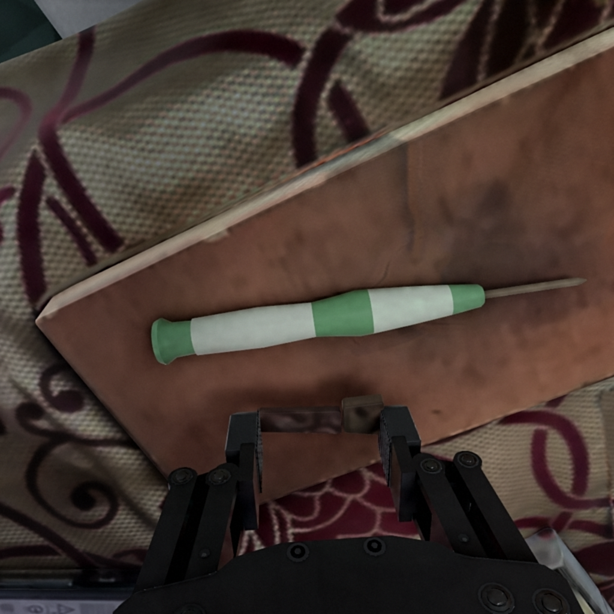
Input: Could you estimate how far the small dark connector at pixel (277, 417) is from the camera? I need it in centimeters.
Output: Around 16.9 centimetres.
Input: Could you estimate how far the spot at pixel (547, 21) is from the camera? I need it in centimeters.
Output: Around 15.6 centimetres.
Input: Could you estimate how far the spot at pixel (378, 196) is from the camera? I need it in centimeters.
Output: Around 16.1 centimetres.
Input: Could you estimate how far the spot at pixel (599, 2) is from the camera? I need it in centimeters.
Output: Around 15.4 centimetres.
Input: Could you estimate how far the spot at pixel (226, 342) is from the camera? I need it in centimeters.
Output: Around 16.9 centimetres.
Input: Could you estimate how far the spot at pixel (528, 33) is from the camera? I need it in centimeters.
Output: Around 15.7 centimetres.
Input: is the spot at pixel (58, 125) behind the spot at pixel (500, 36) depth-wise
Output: Yes.
